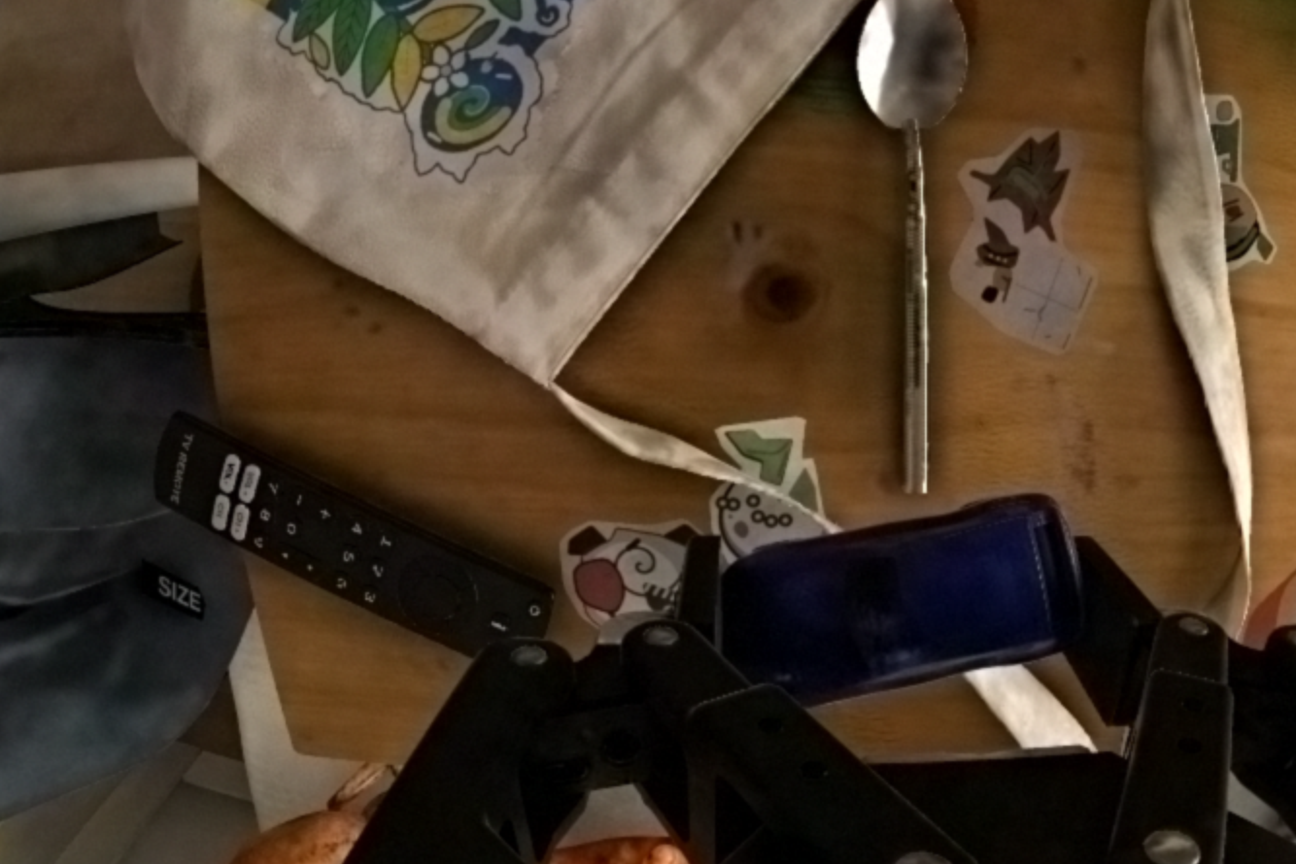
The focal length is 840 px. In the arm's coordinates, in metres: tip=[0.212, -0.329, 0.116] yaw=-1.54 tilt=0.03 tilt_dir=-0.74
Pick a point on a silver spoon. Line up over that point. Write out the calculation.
Silver spoon: at (921, 90)
Going straight down, the gripper lands at: (831, 422)
Gap right in the picture ≈ 0.024 m
Gap up in the picture ≈ 0.106 m
Picture right, in the arm's axes = (cos(yaw), sin(yaw)) = (cos(-1.54), sin(-1.54)) = (0.031, -1.000)
Picture up, in the arm's axes = (-sin(yaw), cos(yaw)) = (1.000, 0.031)
Move = gap right × picture right + gap up × picture up = 0.024 × (0.031, -1.000) + 0.106 × (1.000, 0.031) = (0.107, -0.021) m
Target = tip + move = (0.212, -0.329) + (0.107, -0.021) = (0.319, -0.350) m
Length of the move = √(0.107² + (-0.021)²) = 0.109 m
Lined up before moving (within 0.02 m)? 0.109 ≥ 0.02, so no
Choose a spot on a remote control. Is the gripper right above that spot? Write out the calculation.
Remote control: at (206, 478)
Going straight down, the gripper lands at: (831, 422)
Gap right in the picture ≈ -0.217 m
Gap up in the picture ≈ -0.015 m
Picture right, in the arm's axes = (cos(yaw), sin(yaw)) = (cos(-1.54), sin(-1.54)) = (0.031, -1.000)
Picture up, in the arm's axes = (-sin(yaw), cos(yaw)) = (1.000, 0.031)
Move = gap right × picture right + gap up × picture up = -0.217 × (0.031, -1.000) + (-0.015) × (1.000, 0.031) = (-0.022, 0.217) m
Target = tip + move = (0.212, -0.329) + (-0.022, 0.217) = (0.190, -0.112) m
Length of the move = √((-0.022)² + 0.217²) = 0.218 m
Lined up (within 0.02 m)? 0.218 ≥ 0.02, so no
